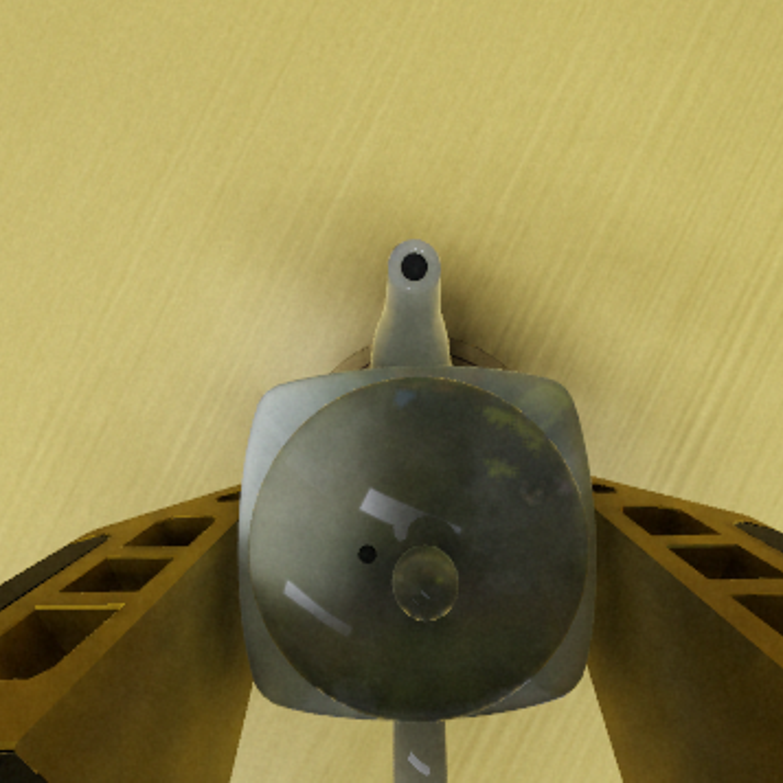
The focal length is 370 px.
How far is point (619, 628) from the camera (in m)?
0.06
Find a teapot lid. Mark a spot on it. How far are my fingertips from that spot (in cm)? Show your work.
Where the fingertips would meet: at (415, 492), depth ≈ 9.5 cm
Teapot lid: at (439, 483), depth ≈ 5.4 cm
Ahead = object depth − fingertip depth = 5.4 − 9.5 = -4.1 cm
Right of the fingertips ≈ 0.2 cm
Down from the fingertips ≈ -1.5 cm
Total distance = √(ahead² + right² + down²) = √((-4.1)² + 0.2² + (-1.5)²) = 4.4 cm
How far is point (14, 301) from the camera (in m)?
0.15
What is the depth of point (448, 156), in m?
0.15
